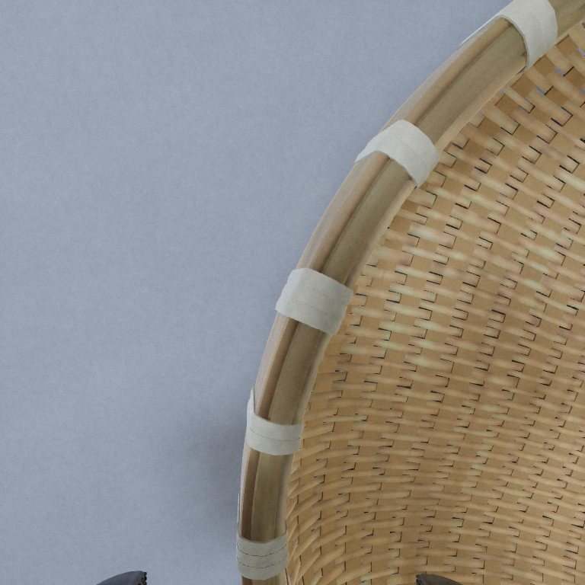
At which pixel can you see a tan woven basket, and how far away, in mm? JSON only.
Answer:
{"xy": [421, 132], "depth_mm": 68}

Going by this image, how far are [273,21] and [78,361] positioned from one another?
12.9 cm

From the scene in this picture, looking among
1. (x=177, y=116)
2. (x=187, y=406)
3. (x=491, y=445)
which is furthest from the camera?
(x=491, y=445)

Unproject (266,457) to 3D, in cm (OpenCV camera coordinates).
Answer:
(-0.5, 3.1, 7.8)

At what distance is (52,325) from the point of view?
13.7 centimetres

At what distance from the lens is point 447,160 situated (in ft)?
0.44

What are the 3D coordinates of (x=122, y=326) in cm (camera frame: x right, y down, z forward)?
(-5.9, 1.2, 14.2)

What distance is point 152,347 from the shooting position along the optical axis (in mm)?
145

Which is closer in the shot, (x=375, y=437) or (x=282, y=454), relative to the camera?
(x=282, y=454)

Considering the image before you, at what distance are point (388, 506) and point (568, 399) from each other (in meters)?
0.09

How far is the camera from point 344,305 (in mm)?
74

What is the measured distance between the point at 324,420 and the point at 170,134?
0.369ft

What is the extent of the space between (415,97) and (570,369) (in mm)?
164

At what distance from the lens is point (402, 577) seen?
0.18 metres

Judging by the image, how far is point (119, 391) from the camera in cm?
14.6

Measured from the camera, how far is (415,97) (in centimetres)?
7.4

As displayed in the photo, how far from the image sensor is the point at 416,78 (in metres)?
0.14

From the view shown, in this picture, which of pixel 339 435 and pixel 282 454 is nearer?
pixel 282 454
